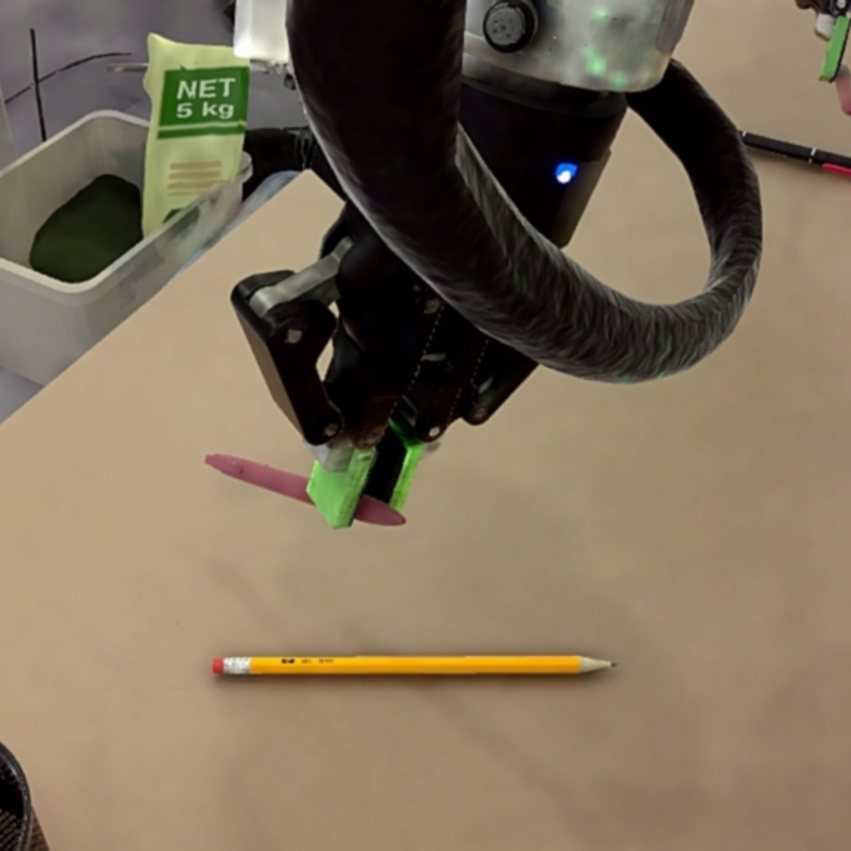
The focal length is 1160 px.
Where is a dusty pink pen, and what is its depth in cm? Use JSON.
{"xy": [241, 469], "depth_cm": 49.2}
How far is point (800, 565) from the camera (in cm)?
57.5
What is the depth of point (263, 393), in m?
0.669
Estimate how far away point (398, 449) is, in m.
0.416
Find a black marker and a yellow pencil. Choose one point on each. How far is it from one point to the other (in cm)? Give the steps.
Black marker: at (770, 145), depth ≈ 85.5 cm
Yellow pencil: at (223, 665), depth ≈ 52.5 cm
Gap in the image plane ≈ 48.1 cm
Depth gap = 85.5 - 52.5 = 33.0 cm
Distance = sqrt(gap in the image plane^2 + depth gap^2) = sqrt(48.1^2 + 33.0^2) = 58.3 cm
